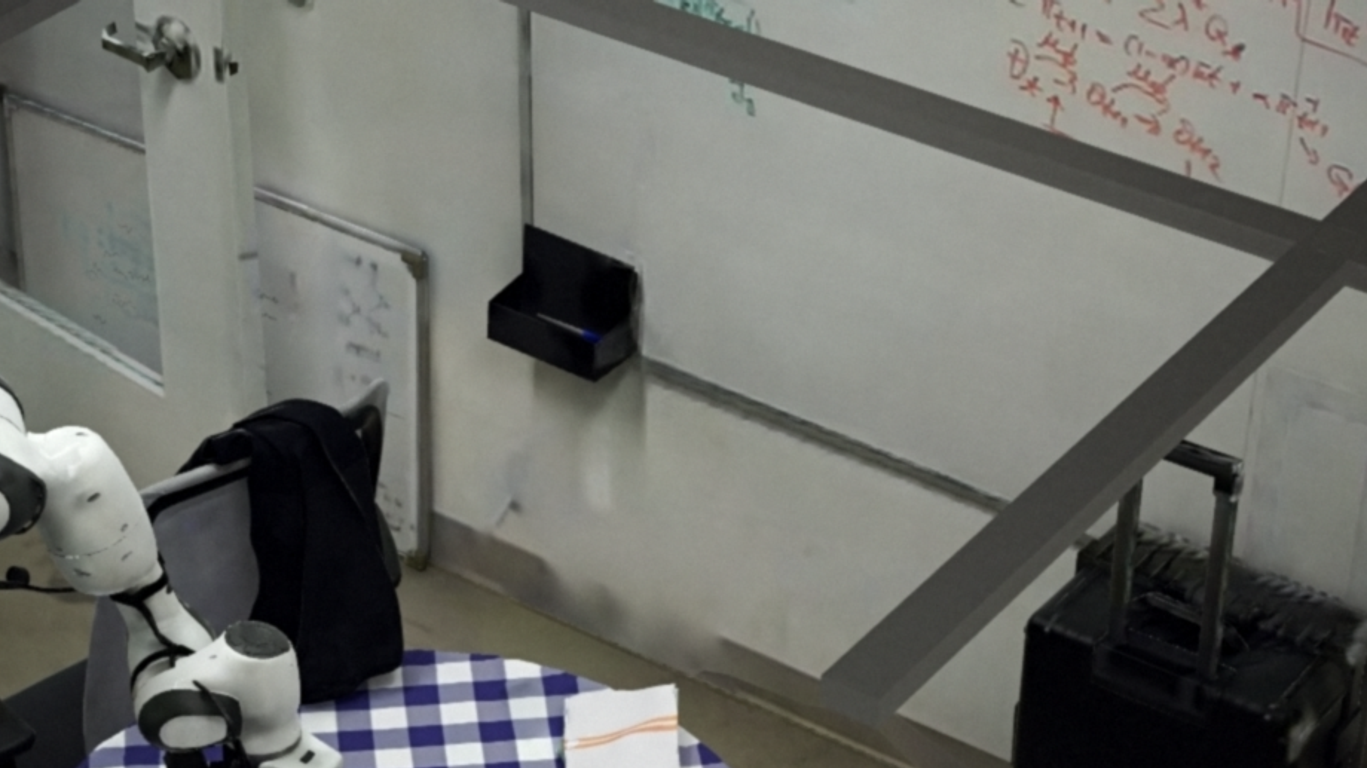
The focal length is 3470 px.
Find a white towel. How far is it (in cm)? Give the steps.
Location: (629, 722)
Edges: (555, 748), (677, 736)
Span in the image = sqrt((677 - 555)^2 + (748 - 736)^2) = 123 px
Actual span ≈ 15.1 cm
Depth = focal length * actual span / span in the image = 3470 * 15.1 / 123 = 426.0 cm
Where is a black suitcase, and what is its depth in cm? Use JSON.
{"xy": [1183, 753], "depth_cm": 463.5}
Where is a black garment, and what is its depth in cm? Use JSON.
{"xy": [335, 648], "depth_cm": 428.5}
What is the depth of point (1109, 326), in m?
4.727
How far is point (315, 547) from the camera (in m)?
4.202
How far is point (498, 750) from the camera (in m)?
4.263
